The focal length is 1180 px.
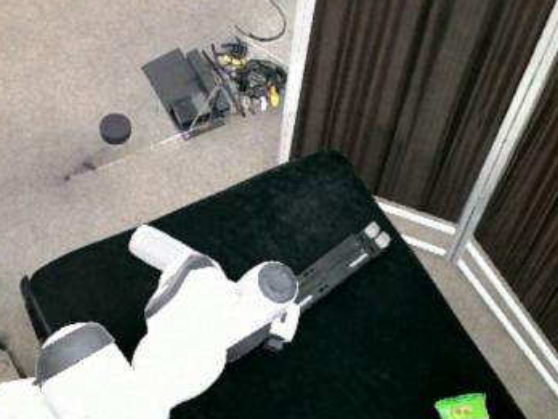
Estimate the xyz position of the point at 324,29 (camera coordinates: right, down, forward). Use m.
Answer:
(0.101, -0.395, 2.608)

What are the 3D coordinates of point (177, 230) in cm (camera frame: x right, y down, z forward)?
(-20.4, 4.2, 237.1)

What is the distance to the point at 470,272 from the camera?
317.7 cm

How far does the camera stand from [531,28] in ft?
7.78

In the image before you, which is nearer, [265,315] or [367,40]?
[265,315]

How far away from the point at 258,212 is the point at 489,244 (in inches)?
32.85

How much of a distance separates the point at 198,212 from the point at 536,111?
2.510 ft

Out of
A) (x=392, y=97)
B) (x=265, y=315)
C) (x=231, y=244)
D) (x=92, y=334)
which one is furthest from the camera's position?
(x=392, y=97)

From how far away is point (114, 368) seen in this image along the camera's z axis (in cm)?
147.4

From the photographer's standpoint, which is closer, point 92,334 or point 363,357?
point 92,334

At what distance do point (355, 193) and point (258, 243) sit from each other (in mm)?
234

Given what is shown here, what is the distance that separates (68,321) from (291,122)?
35.97 inches

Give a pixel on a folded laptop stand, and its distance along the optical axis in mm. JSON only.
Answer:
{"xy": [326, 280], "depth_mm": 2326}

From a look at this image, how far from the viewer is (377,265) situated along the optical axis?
2.37 m

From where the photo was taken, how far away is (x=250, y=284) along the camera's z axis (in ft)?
6.03

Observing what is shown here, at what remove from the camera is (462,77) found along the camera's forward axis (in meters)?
2.58

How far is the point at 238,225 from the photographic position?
2387 millimetres

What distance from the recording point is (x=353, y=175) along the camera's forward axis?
246.6cm
